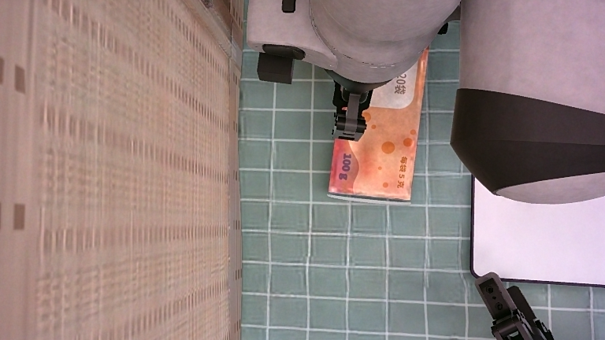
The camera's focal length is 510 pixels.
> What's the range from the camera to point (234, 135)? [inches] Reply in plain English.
Looks like 27.9 inches.
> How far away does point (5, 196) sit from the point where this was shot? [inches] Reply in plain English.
9.5 inches.
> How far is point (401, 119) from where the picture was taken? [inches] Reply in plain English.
23.2 inches from the camera.
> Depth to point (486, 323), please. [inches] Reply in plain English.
Its depth is about 23.6 inches.
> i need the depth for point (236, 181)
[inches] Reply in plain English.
Point (236, 181) sits about 28.2 inches away.
